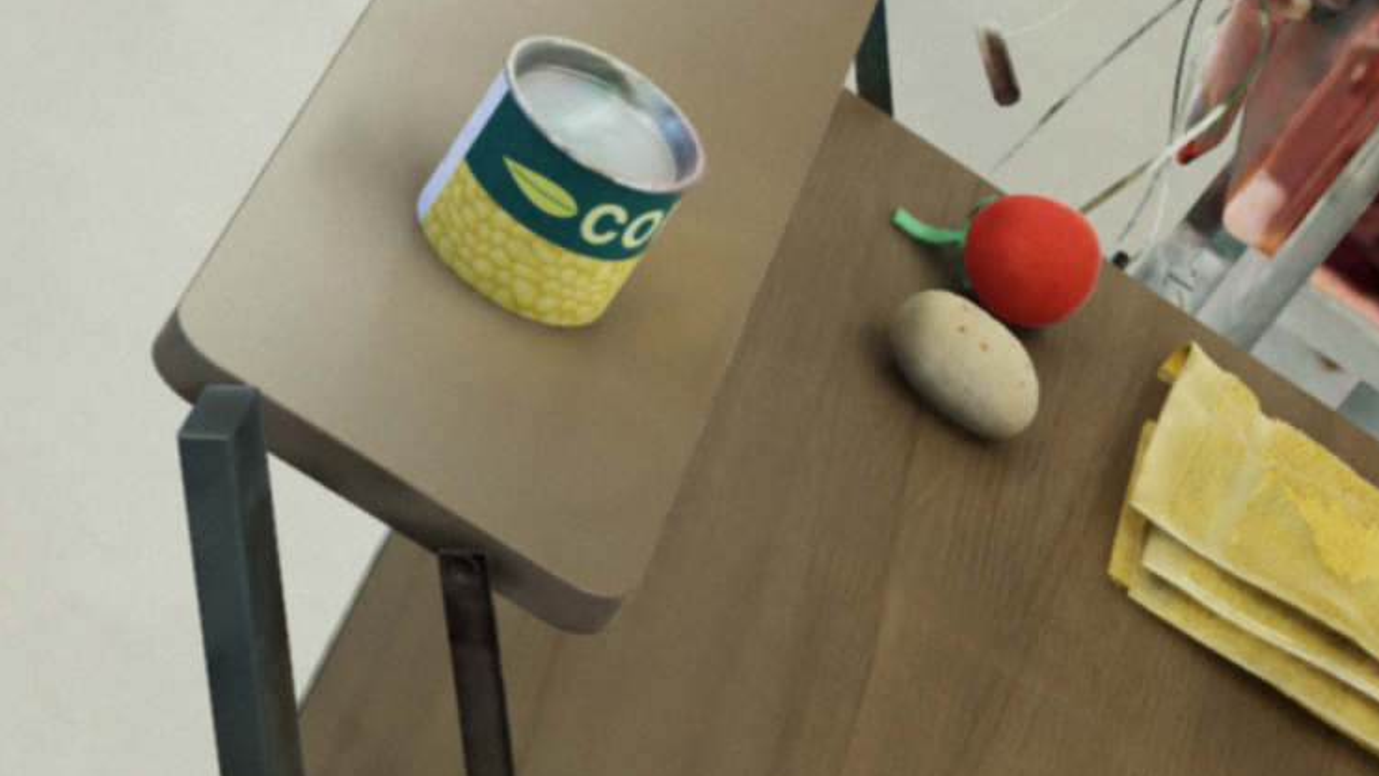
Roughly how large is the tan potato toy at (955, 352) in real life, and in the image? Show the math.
True size ≈ 6.2 cm
Opposite edges: (906, 303), (1027, 424)
Size in the image = √((1027 - 906)² + (424 - 303)²) = 171 px
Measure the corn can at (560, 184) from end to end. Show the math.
True size ≈ 6.3 cm
Opposite edges: (467, 122), (649, 243)
Size in the image = √((649 - 467)² + (243 - 122)²) = 219 px
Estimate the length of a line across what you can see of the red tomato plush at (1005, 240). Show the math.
True size ≈ 4.8 cm
Opposite edges: (964, 285), (1046, 197)
Size in the image = √((1046 - 964)² + (285 - 197)²) = 120 px
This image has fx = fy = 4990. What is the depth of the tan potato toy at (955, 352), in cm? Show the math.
Depth = focal length × true size / size in the image = 4990 × 6.2 / 171 = 180.9 cm
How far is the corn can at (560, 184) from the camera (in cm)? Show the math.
Depth = focal length × true size / size in the image = 4990 × 6.3 / 219 = 143.5 cm
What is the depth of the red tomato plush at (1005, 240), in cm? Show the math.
Depth = focal length × true size / size in the image = 4990 × 4.8 / 120 = 199.6 cm
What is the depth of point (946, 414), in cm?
182.3
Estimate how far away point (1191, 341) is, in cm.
199.0
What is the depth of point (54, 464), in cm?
274.1
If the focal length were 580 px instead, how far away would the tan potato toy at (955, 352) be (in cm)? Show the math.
Depth = focal length × true size / size in the image = 580 × 6.2 / 171 = 21.0 cm
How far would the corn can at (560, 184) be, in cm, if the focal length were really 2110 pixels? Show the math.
Depth = focal length × true size / size in the image = 2110 × 6.3 / 219 = 60.7 cm
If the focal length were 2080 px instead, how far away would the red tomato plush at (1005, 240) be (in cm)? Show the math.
Depth = focal length × true size / size in the image = 2080 × 4.8 / 120 = 83.2 cm
